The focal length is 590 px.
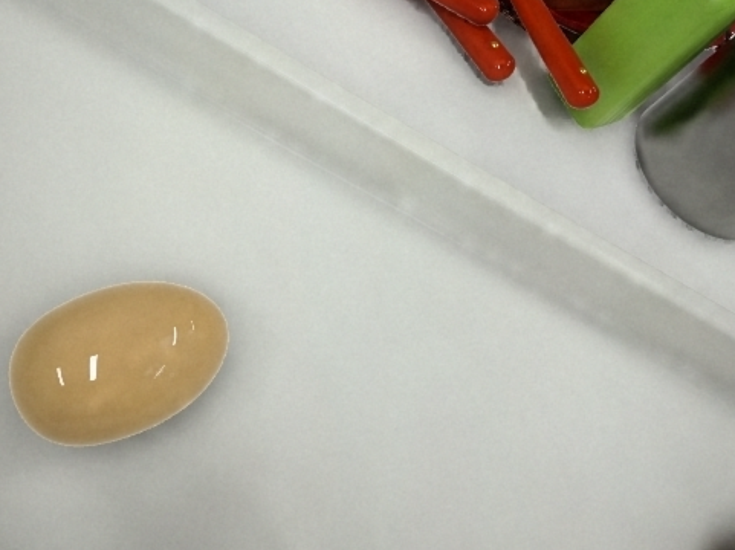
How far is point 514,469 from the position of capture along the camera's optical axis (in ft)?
0.75

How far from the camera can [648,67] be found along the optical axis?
28.3 cm

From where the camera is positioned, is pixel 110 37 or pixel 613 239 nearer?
pixel 110 37

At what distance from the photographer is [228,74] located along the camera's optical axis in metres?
0.24

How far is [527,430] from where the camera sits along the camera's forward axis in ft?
0.78

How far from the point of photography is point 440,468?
0.22m

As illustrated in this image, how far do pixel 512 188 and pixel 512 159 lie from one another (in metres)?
0.06

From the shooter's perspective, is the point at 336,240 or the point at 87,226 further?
the point at 336,240

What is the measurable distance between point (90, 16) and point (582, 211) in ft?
0.80

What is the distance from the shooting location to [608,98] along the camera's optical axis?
0.995ft

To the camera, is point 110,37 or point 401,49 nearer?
point 110,37

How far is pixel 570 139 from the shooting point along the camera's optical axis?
319 mm

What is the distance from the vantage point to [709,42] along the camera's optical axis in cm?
28.4

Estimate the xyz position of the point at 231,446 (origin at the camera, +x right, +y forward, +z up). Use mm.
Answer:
(-46, 197, -58)

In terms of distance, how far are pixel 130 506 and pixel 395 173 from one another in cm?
15.8

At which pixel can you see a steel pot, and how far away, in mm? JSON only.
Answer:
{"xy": [694, 138], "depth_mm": 294}

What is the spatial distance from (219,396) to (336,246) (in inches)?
3.01

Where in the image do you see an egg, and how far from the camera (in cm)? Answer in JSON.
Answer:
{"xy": [103, 390], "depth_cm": 15.1}

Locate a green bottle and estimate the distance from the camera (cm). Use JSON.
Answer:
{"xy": [674, 34], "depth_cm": 26.7}

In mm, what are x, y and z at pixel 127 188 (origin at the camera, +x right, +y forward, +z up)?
(-92, 218, 33)
